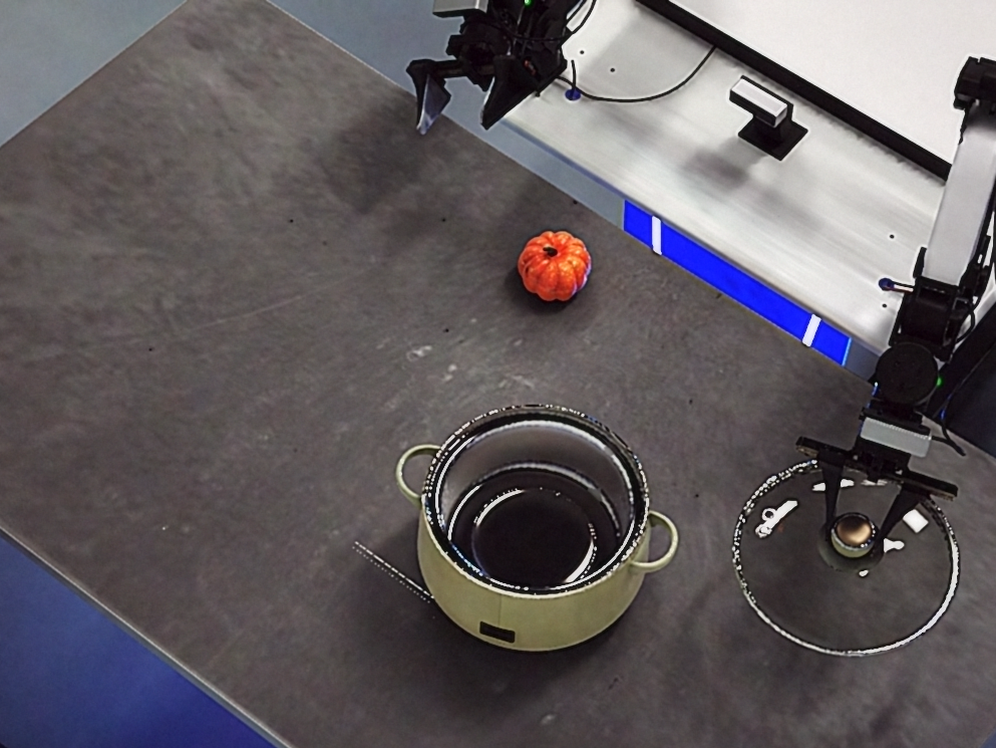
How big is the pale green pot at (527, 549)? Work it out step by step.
Real size ≈ 26.5 cm
Edges: (484, 414), (589, 638)
Size in the image = √((589 - 484)² + (638 - 414)²) = 247 px
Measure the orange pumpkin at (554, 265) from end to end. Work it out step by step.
Real size ≈ 8.1 cm
Edges: (524, 248), (584, 283)
Size in the image = √((584 - 524)² + (283 - 248)²) = 69 px
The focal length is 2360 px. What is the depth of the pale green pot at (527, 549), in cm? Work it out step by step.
Depth = focal length · real size / size in the image = 2360 · 26.5 / 247 = 253.2 cm
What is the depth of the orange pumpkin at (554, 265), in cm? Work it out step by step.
Depth = focal length · real size / size in the image = 2360 · 8.1 / 69 = 277.0 cm
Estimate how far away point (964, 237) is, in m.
2.402
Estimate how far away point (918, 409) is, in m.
2.415
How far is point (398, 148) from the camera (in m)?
2.898
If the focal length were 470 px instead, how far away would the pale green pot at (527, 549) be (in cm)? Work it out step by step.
Depth = focal length · real size / size in the image = 470 · 26.5 / 247 = 50.4 cm
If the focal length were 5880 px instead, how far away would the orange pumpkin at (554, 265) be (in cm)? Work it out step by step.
Depth = focal length · real size / size in the image = 5880 · 8.1 / 69 = 690.3 cm
